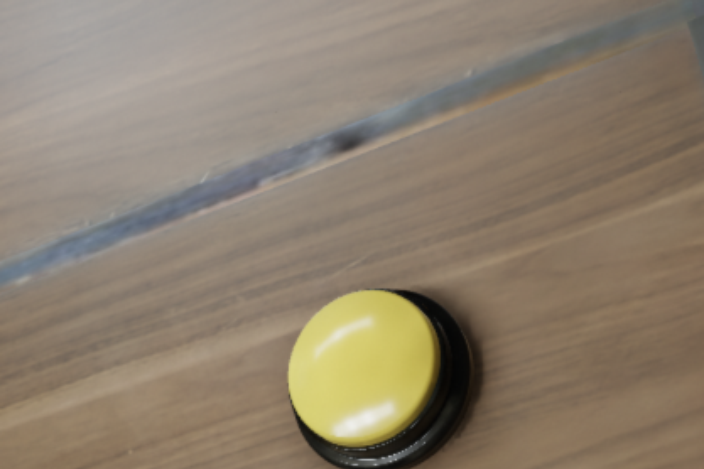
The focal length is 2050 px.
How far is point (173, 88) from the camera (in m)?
1.052
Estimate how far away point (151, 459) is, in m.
0.980
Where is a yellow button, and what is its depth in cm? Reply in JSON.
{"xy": [394, 409], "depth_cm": 90.0}
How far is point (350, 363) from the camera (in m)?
0.911
